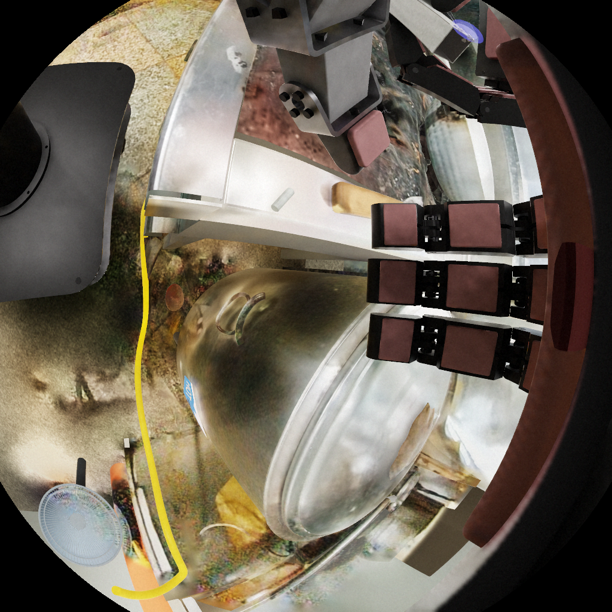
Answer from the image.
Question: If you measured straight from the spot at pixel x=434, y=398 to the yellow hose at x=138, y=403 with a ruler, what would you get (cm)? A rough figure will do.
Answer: 68 cm

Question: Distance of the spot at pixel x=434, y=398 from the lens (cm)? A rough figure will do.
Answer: 41 cm

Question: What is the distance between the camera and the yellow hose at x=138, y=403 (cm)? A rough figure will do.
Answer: 48 cm

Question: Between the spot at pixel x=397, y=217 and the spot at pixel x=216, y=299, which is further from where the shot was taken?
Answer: the spot at pixel x=216, y=299

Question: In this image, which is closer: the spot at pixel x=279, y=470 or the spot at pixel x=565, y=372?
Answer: the spot at pixel x=565, y=372

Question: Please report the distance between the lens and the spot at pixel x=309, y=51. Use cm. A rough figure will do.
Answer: 4 cm

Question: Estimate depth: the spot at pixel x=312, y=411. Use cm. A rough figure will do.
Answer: 24 cm

